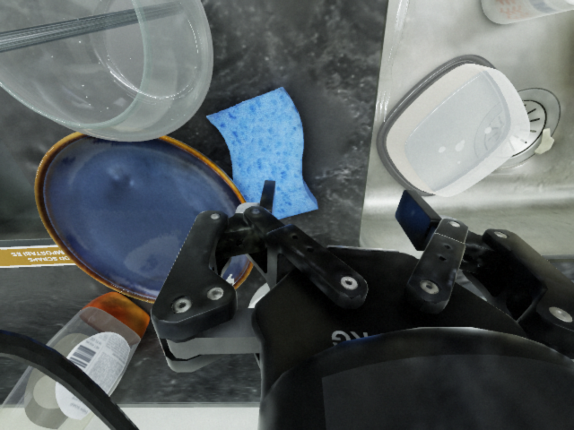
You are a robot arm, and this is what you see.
**Question:** What distance is the spot at pixel (389, 218) from the camera at in cm?
**Answer:** 39.9 cm

**Question:** distance from the food tub at (453, 135) to the scrap at (544, 147) in cm?
**Answer:** 19.9 cm

**Question:** Less than 20 cm between the lens and the scrap at (544, 147)? (Y/N)
**Answer:** N

**Question:** Find the distance between the food tub at (453, 135) and the camera. I need it in cm.
**Answer:** 31.0 cm

**Question:** Distance from the spot at pixel (35, 135) to the spot at pixel (99, 202) in cm?
**Answer:** 8.1 cm

**Question:** The spot at pixel (537, 0) is how far from the camera in cm?
**Answer:** 23.3 cm

**Question:** How far does the spot at pixel (35, 135) lie from the point of view of this shot in cm?
**Answer:** 23.4 cm

**Question:** What is the depth value of the spot at pixel (521, 286) in cm?
**Answer:** 9.4 cm

